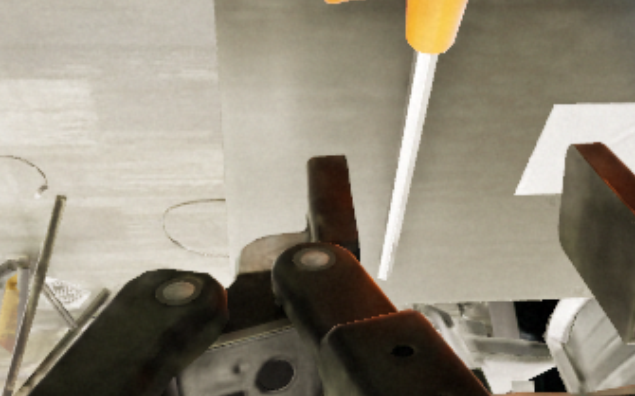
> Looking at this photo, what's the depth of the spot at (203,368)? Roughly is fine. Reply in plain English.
The estimated depth of the spot at (203,368) from the camera is 11 cm.
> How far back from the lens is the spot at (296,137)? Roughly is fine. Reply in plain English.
The spot at (296,137) sits 24 cm from the camera.
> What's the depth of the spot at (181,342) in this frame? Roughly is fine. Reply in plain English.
The distance from the camera to the spot at (181,342) is 10 cm.
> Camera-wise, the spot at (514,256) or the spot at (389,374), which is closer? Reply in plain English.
Of the spot at (514,256) and the spot at (389,374), the one in front from the camera's view is the spot at (389,374).
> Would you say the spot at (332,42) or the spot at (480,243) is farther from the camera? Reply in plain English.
As for the spot at (332,42) and the spot at (480,243), the farther away is the spot at (480,243).
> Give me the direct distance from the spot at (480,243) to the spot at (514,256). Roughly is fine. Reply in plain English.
The spot at (480,243) and the spot at (514,256) are 2 cm apart.
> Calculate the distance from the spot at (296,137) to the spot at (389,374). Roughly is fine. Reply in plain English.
Measured in 3D, the distance from the spot at (296,137) to the spot at (389,374) is 16 cm.
